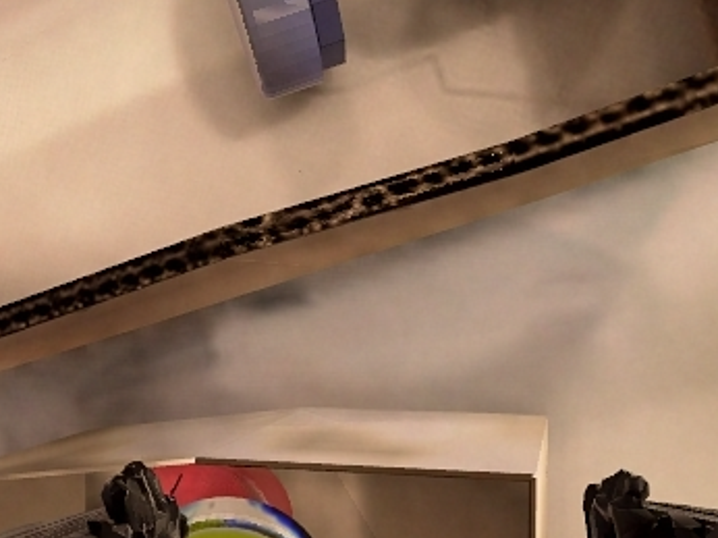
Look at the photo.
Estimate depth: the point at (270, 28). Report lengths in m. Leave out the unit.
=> 0.165
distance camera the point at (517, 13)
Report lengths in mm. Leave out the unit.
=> 189
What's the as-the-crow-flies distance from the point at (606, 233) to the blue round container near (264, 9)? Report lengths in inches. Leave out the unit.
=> 3.2
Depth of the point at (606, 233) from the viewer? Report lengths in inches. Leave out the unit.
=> 7.4
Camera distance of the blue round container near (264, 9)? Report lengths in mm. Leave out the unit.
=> 163
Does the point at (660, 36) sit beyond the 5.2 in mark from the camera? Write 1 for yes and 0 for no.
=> 1
